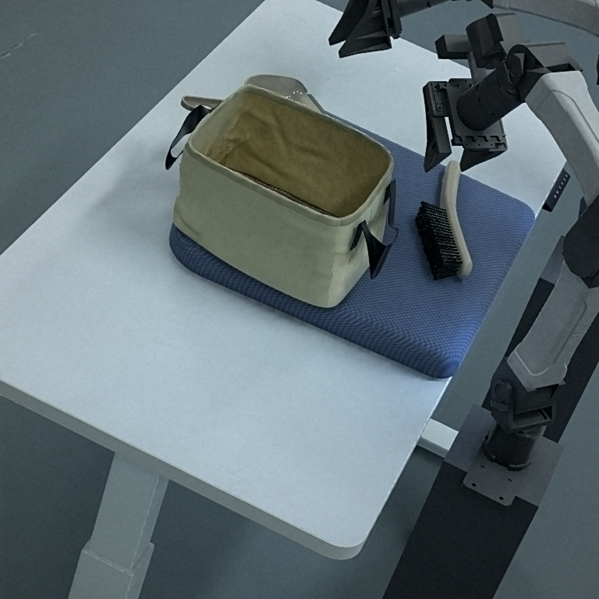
How far do you reckon the beige brush near <440, 242> is from the beige fabric basket near <244, 200>? Tell me briefly. Around 0.33 meters, point to point.
How far does the camera sit from the spot at pixel <207, 580>? Tell me briefly. I'd estimate 2.92 meters.
The spot at pixel <222, 580> is it farther from camera than the spot at pixel <22, 267>? yes
The beige brush near <440, 242> and the spot at pixel <575, 101>: which is further from the camera? Tell me briefly. The beige brush near <440, 242>, by depth.
How far is the beige fabric basket near <244, 200> from me, looking through this camera? Tell me briefly. About 2.26 meters from the camera.
depth from camera for the spot at pixel <23, 143>
Tell me briefly. I'd say 3.75 meters.
